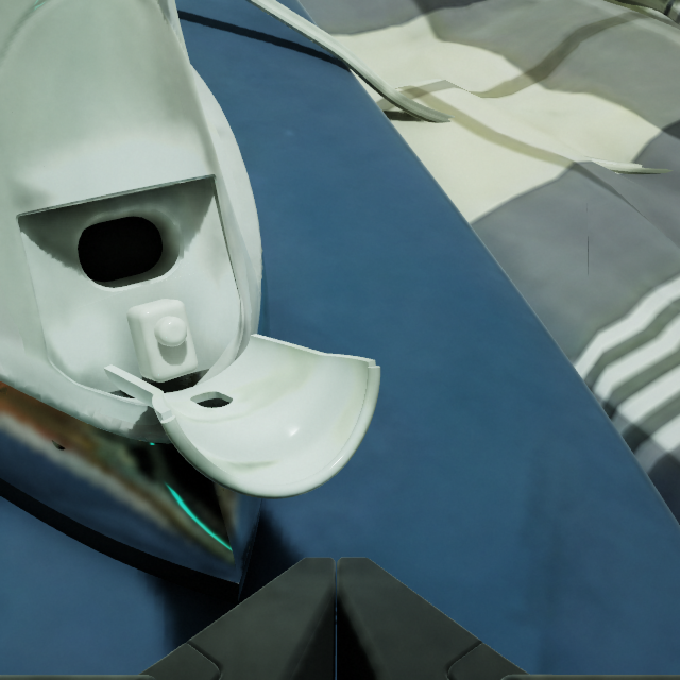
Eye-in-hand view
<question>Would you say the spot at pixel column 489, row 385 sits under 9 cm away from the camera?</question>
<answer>no</answer>
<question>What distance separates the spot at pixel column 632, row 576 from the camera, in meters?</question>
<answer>Close to 0.161 m.</answer>
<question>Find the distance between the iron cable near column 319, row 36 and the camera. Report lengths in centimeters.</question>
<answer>It's 30.3 cm away.</answer>
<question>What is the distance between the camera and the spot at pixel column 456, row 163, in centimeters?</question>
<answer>That's 29.9 cm.</answer>
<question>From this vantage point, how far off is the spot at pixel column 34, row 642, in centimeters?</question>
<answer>I'd say 13.2 cm.</answer>
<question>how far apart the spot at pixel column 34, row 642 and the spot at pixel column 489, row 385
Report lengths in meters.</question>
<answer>About 0.112 m apart.</answer>
